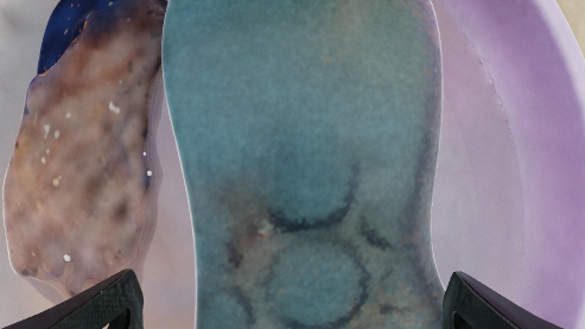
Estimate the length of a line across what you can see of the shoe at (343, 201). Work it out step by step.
Physical size ≈ 7.9 cm
Opposite edges: (188, 207), (432, 198)
Size in pixels = √((432 - 188)² + (207 - 198)²) = 244 px
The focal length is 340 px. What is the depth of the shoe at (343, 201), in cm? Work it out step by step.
Distance from the camera = focal length · physical size / size in pixels = 340 · 7.9 / 244 = 11.0 cm
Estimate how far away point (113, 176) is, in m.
0.13
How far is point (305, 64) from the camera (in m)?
0.10
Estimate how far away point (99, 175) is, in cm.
13.1
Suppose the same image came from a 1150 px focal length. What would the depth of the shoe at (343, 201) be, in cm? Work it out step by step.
Distance from the camera = focal length · physical size / size in pixels = 1150 · 7.9 / 244 = 37.2 cm
